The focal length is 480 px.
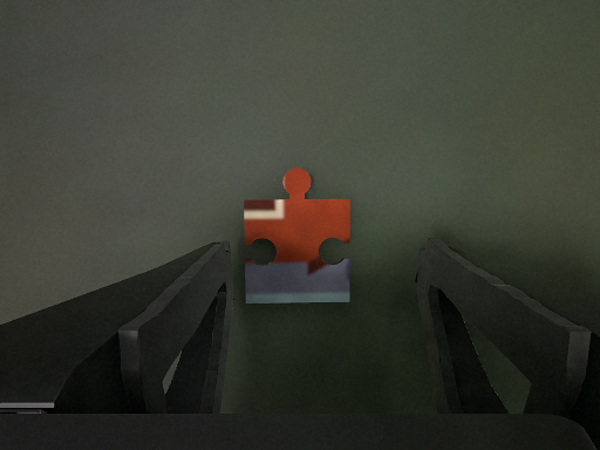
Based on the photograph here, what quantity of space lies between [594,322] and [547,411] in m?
0.01

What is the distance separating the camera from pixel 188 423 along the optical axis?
0.140 ft

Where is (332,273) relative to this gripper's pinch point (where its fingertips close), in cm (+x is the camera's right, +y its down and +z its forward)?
(0.3, 0.5, 1.3)

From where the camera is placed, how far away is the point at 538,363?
0.07 metres

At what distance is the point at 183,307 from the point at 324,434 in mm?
40

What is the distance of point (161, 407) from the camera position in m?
0.07

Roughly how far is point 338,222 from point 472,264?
0.166 feet

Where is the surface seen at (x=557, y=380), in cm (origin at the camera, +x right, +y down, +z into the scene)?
(3.3, 2.0, 6.1)

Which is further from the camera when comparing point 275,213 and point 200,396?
point 275,213

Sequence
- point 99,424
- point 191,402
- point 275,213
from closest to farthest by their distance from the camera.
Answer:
point 99,424 → point 191,402 → point 275,213

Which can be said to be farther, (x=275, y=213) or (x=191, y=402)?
(x=275, y=213)

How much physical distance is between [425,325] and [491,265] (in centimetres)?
2.9

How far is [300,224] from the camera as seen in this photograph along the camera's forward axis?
0.14m

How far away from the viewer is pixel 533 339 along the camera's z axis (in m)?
0.07

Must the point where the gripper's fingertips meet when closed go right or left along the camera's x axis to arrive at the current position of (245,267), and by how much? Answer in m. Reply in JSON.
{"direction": "left", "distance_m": 0.022}

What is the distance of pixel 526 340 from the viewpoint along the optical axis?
0.223 feet

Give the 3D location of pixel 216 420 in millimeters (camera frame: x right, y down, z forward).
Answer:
(-8, 18, 43)

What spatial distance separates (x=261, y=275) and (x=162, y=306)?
70mm

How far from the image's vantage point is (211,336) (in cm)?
10.8

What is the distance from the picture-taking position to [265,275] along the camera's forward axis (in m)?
0.14

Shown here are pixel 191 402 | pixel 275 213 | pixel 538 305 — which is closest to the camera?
pixel 538 305

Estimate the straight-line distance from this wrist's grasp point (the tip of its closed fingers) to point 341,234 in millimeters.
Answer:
15

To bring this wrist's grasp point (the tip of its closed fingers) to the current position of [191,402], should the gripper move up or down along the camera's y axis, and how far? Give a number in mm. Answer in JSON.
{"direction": "down", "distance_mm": 28}

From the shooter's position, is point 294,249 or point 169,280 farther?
point 294,249

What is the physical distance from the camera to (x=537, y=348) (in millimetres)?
65

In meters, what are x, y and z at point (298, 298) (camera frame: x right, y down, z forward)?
(-0.001, 0.021, 0.138)
